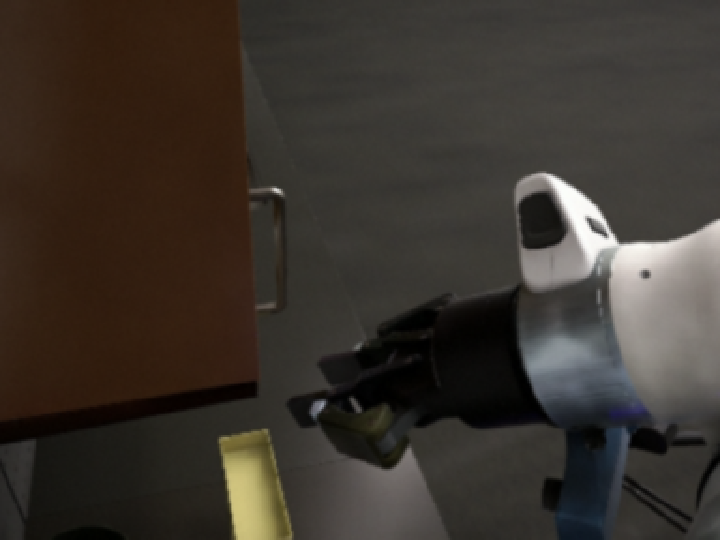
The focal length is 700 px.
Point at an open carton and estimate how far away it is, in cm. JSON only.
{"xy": [259, 497], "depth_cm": 85.8}
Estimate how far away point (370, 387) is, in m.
0.415
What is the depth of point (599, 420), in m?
0.330
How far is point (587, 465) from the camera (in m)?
0.359
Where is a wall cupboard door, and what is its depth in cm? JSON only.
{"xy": [276, 308], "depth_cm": 62.3}
